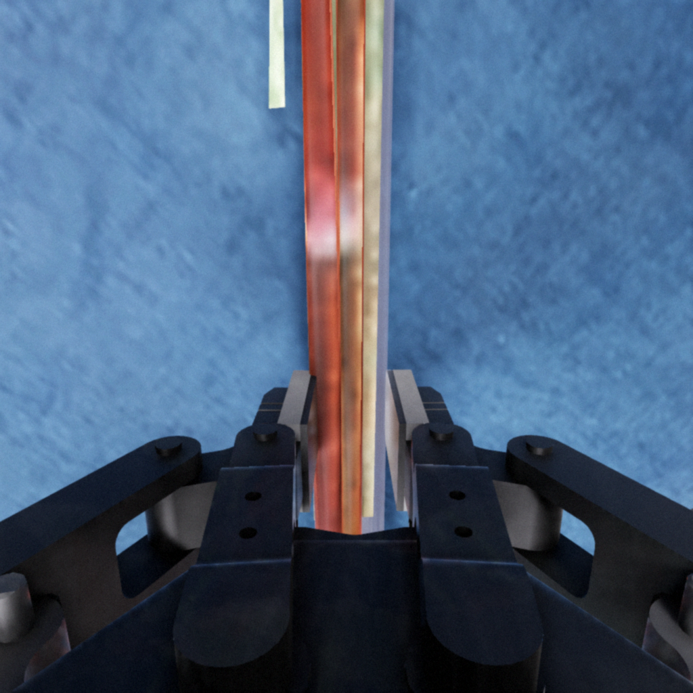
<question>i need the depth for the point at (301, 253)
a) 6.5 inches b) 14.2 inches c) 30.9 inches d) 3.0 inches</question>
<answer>a</answer>
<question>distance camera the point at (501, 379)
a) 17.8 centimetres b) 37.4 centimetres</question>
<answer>a</answer>
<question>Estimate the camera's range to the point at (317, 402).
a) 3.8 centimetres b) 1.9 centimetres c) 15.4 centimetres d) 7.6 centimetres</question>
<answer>c</answer>
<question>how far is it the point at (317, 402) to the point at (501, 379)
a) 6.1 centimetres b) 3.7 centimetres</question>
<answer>a</answer>
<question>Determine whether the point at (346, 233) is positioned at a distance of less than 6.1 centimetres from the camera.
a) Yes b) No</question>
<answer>b</answer>
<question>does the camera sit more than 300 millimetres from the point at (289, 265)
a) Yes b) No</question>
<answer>b</answer>
